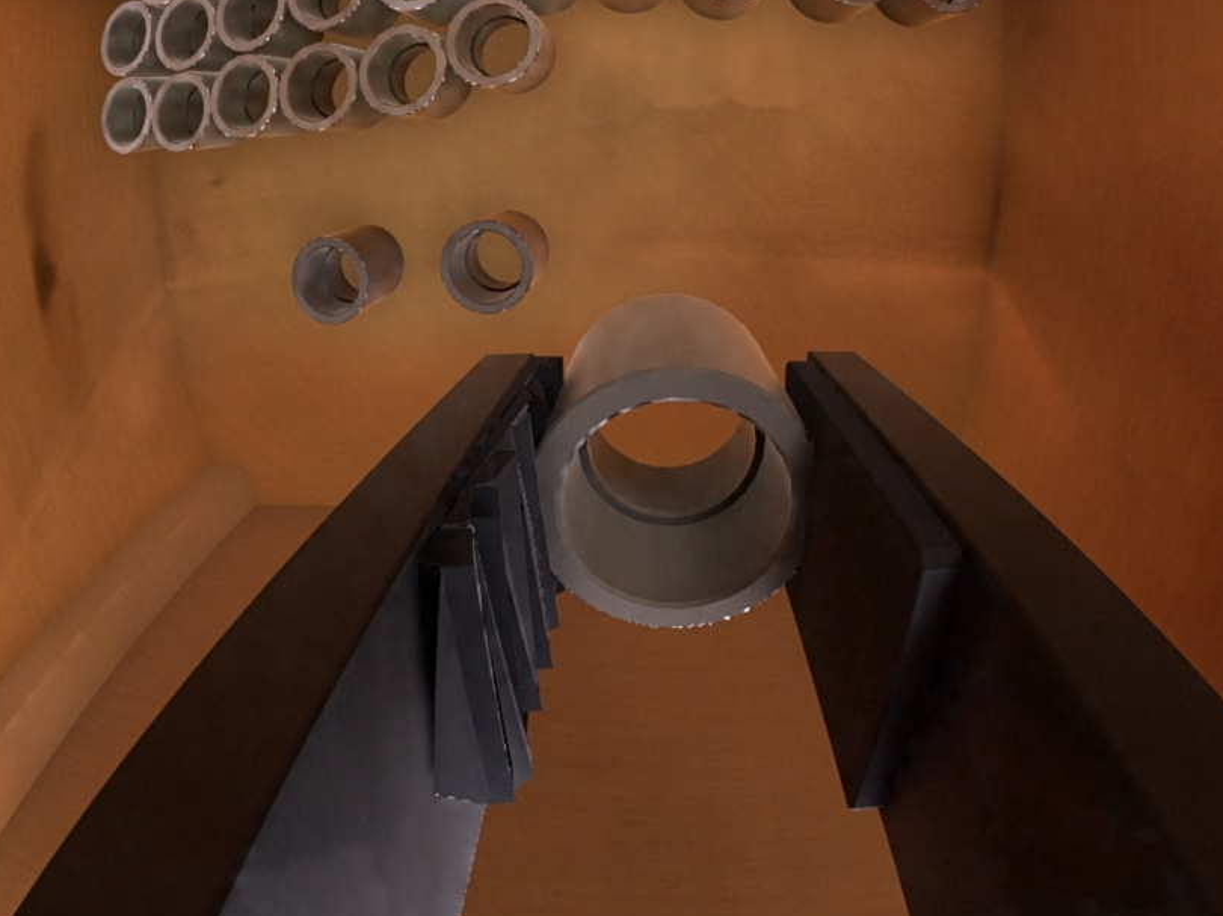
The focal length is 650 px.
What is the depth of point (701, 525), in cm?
8.7
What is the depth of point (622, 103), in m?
0.217
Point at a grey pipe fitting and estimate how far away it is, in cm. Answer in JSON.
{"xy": [622, 539], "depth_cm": 8.3}
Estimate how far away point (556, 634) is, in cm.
21.5
